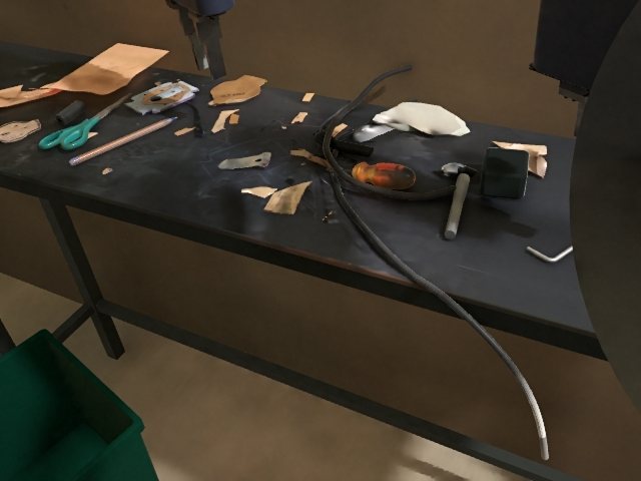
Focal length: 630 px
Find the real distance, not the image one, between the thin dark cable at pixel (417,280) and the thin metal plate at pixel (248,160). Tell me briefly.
Roughly 11.5 in.
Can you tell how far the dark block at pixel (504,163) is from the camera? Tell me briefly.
The depth is 26.9 in.
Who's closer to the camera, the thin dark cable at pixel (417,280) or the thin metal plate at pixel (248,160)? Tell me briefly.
Looks like the thin dark cable.
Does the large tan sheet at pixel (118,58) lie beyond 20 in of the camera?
yes
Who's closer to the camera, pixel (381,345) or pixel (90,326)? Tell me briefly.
Should be pixel (381,345).
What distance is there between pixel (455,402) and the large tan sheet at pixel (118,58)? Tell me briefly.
Roughly 37.3 in in a straight line.
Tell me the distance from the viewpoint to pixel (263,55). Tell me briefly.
Around 40.5 in.
